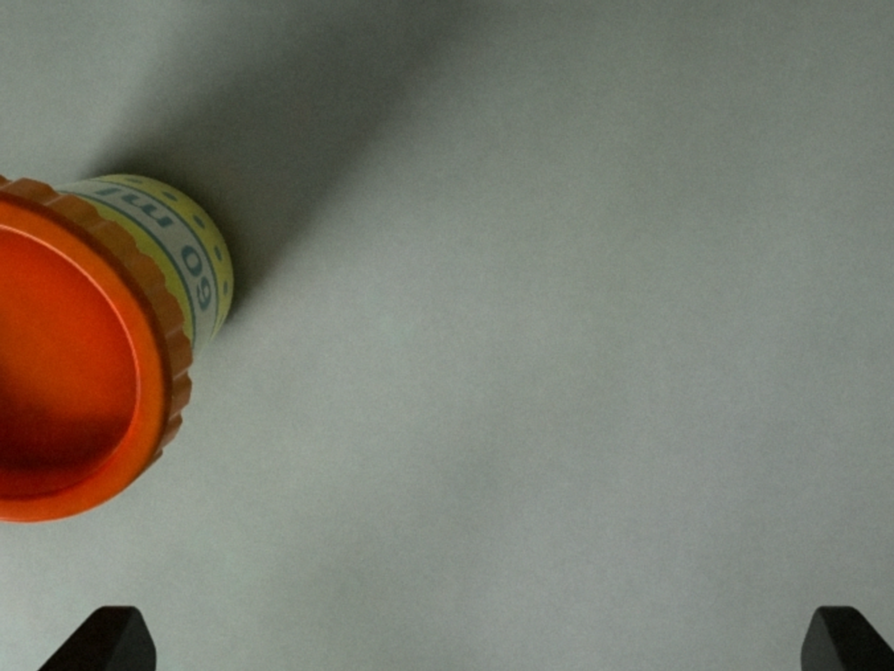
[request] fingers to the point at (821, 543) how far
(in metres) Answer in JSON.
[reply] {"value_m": 0.121}
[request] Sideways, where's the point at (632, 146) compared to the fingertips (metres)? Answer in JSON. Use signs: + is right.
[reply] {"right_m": 0.027}
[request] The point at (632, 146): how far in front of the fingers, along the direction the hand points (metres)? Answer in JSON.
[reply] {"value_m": 0.098}
